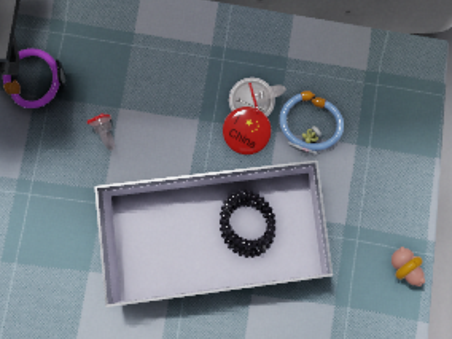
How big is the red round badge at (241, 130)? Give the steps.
Physical size ≈ 4.4 cm
Endpoints: (222, 130), (270, 130)
Size in the image = 270 - 222 = 48 px
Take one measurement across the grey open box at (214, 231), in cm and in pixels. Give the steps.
Physical size ≈ 19.4 cm
Endpoints: (100, 246), (324, 218)
Size in the image = √((324 - 100)² + (246 - 218)²) = 226 px
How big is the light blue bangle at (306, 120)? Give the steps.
Physical size ≈ 5.9 cm
Endpoints: (288, 101), (332, 146)
Size in the image = √((332 - 288)² + (146 - 101)²) = 63 px
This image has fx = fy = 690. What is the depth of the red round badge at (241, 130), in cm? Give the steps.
Depth = focal length × physical size / size in the image = 690 × 4.4 / 48 = 63.3 cm
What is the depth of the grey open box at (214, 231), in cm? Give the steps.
Depth = focal length × physical size / size in the image = 690 × 19.4 / 226 = 59.2 cm
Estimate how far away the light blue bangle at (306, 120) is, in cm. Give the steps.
Depth = focal length × physical size / size in the image = 690 × 5.9 / 63 = 64.6 cm
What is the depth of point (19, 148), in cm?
62.9
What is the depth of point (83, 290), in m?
0.62
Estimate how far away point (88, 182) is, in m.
0.63
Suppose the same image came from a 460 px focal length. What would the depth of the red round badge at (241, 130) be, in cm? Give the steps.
Depth = focal length × physical size / size in the image = 460 × 4.4 / 48 = 42.2 cm
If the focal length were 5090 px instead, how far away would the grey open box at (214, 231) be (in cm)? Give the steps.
Depth = focal length × physical size / size in the image = 5090 × 19.4 / 226 = 436.9 cm
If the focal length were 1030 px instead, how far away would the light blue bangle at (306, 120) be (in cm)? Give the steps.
Depth = focal length × physical size / size in the image = 1030 × 5.9 / 63 = 96.5 cm
